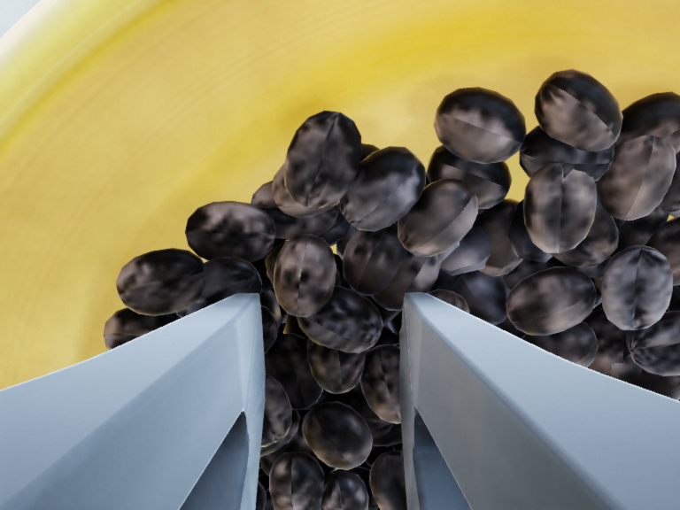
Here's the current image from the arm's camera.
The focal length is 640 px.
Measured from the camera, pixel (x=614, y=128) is 69 millimeters away.
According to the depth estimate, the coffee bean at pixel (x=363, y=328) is 79 millimeters from the camera.
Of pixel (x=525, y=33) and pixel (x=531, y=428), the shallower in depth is pixel (x=531, y=428).
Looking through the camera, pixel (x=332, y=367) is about 81 millimeters away.
